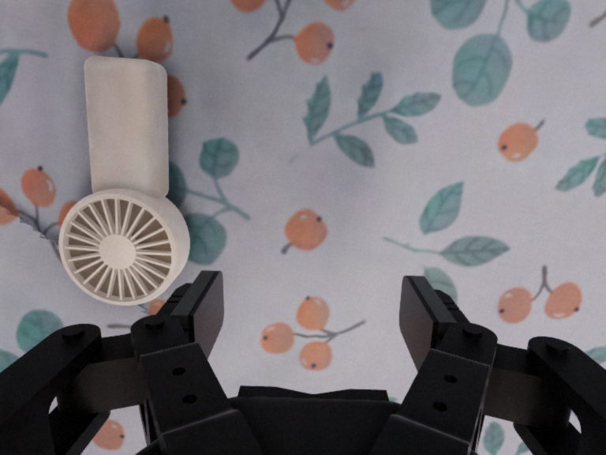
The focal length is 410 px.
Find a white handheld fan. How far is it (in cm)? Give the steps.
Position in the image: (128, 216)
Edge pixels: (115, 304), (151, 60)
Size in pixels = sqrt((151 - 115)^2 + (304 - 60)^2) = 247 px
Physical size: about 12.6 cm
Distance = focal length * physical size / size in pixels = 410 * 12.6 / 247 = 20.9 cm
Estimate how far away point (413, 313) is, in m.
0.135
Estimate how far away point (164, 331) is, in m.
0.104
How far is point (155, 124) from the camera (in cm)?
20.5
